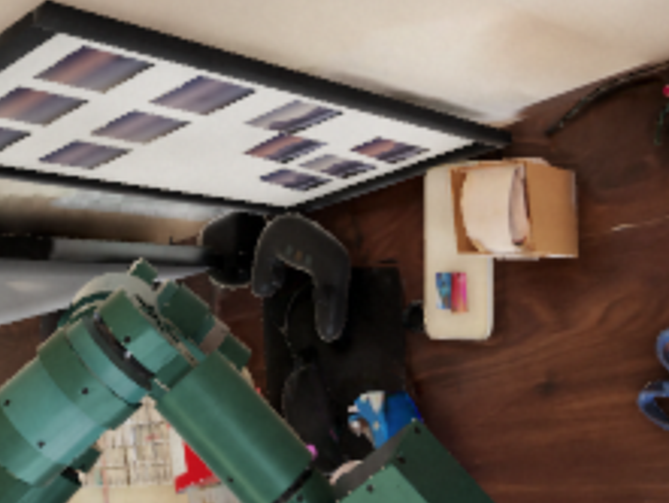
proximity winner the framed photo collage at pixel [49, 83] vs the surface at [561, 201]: The framed photo collage at pixel [49, 83].
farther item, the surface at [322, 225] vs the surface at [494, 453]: The surface at [322, 225].
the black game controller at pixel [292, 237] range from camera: 1050 millimeters.
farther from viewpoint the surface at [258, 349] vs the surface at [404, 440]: The surface at [258, 349].
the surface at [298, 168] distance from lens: 949 millimeters.
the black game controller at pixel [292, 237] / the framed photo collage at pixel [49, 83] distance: 398 millimeters.
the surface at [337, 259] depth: 1007 millimeters.
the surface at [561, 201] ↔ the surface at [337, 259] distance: 282 millimeters.
